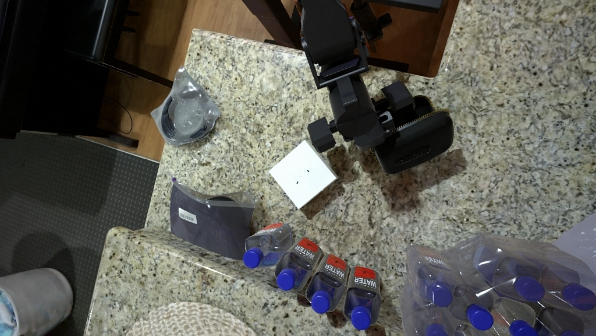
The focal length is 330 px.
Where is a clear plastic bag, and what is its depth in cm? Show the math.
Pixel: (188, 103)
Opposite edges: (160, 133), (204, 90)
Span in the image = sqrt((204 - 160)**2 + (133 - 90)**2) = 62 px
Physical span ~ 14.5 cm
Depth = focal length * physical span / span in the image = 330 * 14.5 / 62 = 77.2 cm
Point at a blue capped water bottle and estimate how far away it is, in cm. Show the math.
Pixel: (331, 273)
Opposite edges: (314, 275), (344, 291)
Span in the image = sqrt((344 - 314)**2 + (291 - 275)**2) = 34 px
Physical span ~ 5.8 cm
Depth = focal length * physical span / span in the image = 330 * 5.8 / 34 = 56.3 cm
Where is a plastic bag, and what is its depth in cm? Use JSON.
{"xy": [234, 219], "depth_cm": 65.8}
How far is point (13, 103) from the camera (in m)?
1.118
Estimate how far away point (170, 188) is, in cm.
77.5
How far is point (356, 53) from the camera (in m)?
1.512
